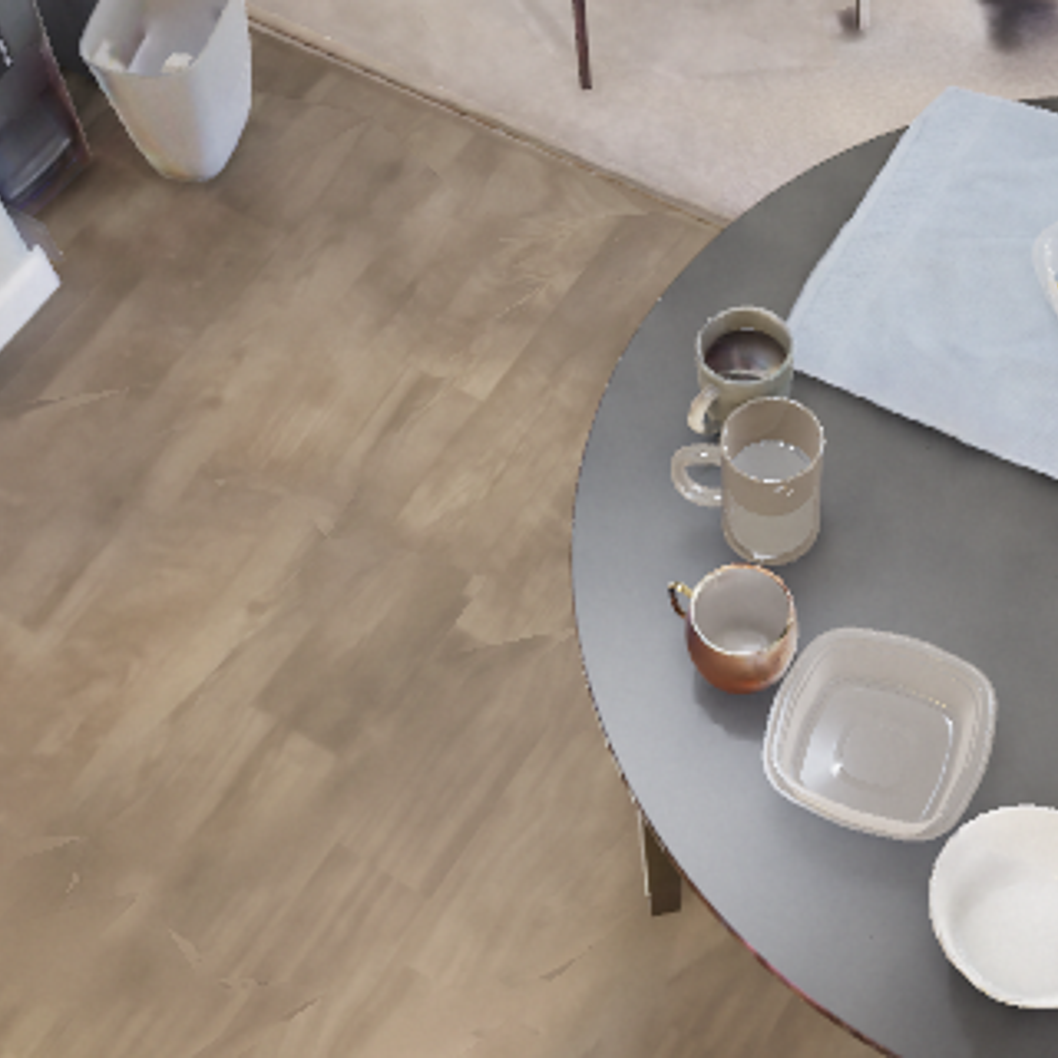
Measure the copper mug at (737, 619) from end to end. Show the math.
Actual size ≈ 11.0 cm
Edges: (720, 569), (761, 690)
Size in pixels = √((761 − 720)² + (690 − 569)²) = 128 px
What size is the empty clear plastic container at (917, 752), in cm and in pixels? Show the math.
Actual size ≈ 17.8 cm
Edges: (783, 683), (978, 780)
Size in pixels = √((978 − 783)² + (780 − 683)²) = 218 px
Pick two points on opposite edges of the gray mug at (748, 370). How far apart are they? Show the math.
Actual size ≈ 8.6 cm
Edges: (698, 370), (792, 370)
Size in pixels = 792 − 698 = 94 px
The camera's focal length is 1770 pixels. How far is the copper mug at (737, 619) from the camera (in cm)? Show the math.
Distance = focal length × actual size ÷ size in pixels = 1770 × 11.0 ÷ 128 = 152.1 cm
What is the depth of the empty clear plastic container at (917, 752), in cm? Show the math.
Distance = focal length × actual size ÷ size in pixels = 1770 × 17.8 ÷ 218 = 144.5 cm
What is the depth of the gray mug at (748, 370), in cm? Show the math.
Distance = focal length × actual size ÷ size in pixels = 1770 × 8.6 ÷ 94 = 161.9 cm
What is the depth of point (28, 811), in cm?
239.6
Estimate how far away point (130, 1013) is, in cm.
224.3
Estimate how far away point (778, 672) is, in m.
1.520
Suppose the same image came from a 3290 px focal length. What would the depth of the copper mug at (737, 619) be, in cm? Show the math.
Distance = focal length × actual size ÷ size in pixels = 3290 × 11.0 ÷ 128 = 282.7 cm
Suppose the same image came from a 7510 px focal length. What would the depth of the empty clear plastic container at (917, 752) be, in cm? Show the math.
Distance = focal length × actual size ÷ size in pixels = 7510 × 17.8 ÷ 218 = 613.2 cm
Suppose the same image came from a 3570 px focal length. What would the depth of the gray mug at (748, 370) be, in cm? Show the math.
Distance = focal length × actual size ÷ size in pixels = 3570 × 8.6 ÷ 94 = 326.6 cm
